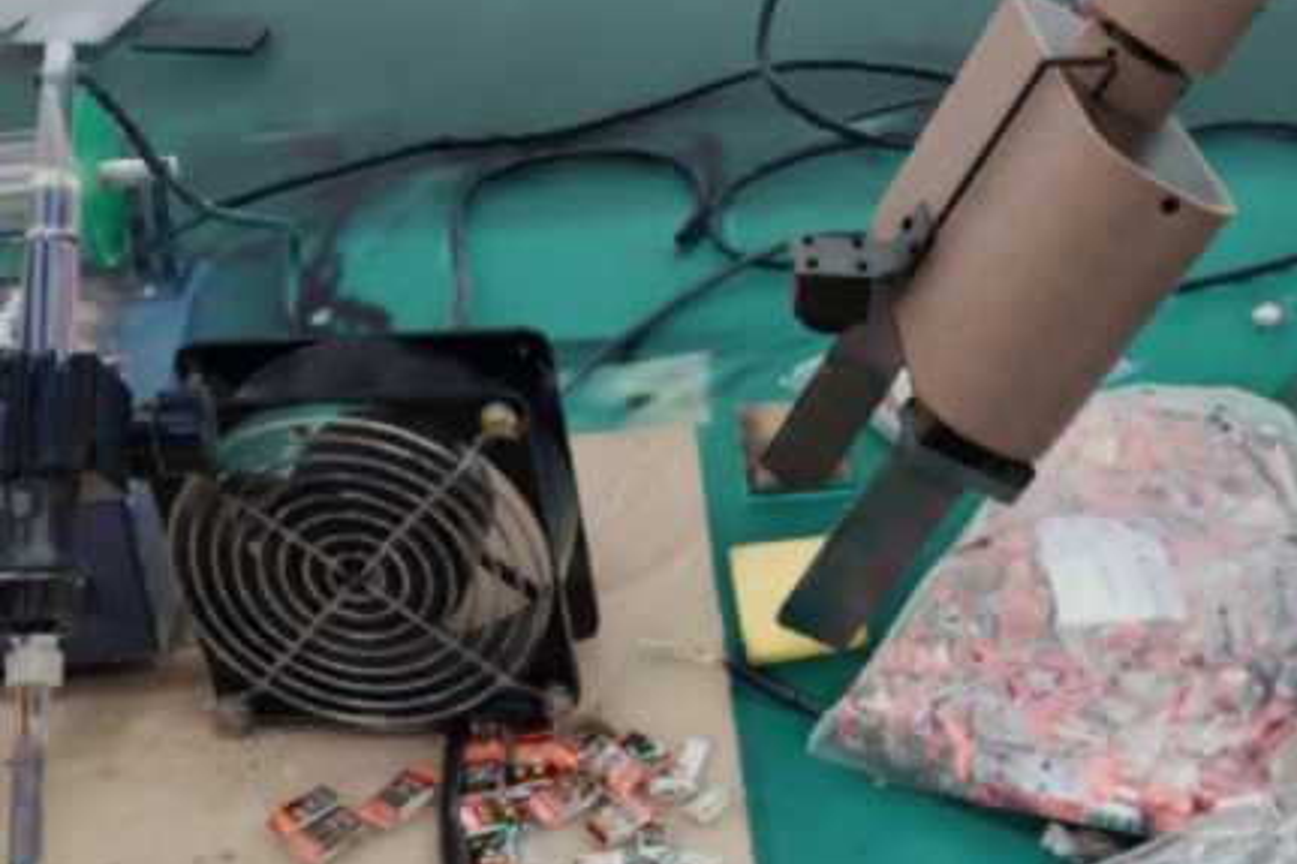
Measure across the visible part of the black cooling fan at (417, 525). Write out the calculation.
Real span ~ 12.7 cm
Endpoints: (166, 536), (583, 518)
Span in pixels = sqrt((583 - 166)**2 + (536 - 518)**2) = 417 px
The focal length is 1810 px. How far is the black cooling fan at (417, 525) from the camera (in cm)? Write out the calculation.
Distance from the camera = focal length * real span / span in pixels = 1810 * 12.7 / 417 = 55.1 cm
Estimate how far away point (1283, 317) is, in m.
0.809
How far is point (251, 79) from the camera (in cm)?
113.8
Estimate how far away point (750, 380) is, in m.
0.782
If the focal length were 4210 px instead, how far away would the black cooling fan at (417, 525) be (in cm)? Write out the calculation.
Distance from the camera = focal length * real span / span in pixels = 4210 * 12.7 / 417 = 128.2 cm
